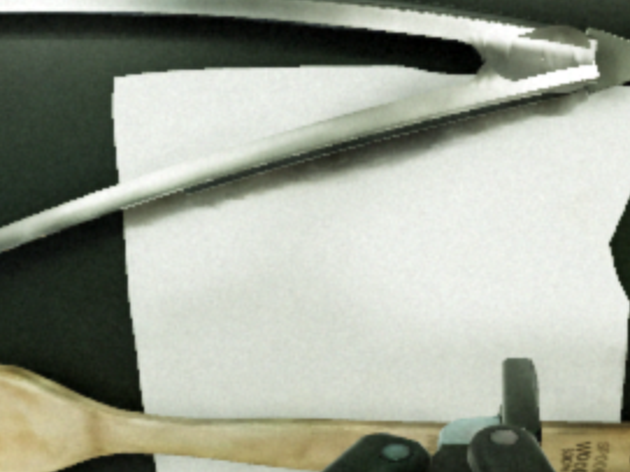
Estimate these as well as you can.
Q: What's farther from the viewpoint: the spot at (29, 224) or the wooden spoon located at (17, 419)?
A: The wooden spoon located at (17, 419).
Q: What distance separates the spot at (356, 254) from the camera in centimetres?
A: Approximately 22.7 cm.
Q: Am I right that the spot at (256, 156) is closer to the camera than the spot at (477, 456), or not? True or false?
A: False.
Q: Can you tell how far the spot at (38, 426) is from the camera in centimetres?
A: Approximately 26.0 cm.
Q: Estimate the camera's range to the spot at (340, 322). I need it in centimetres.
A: Approximately 23.4 cm.
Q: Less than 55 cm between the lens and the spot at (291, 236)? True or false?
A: True.
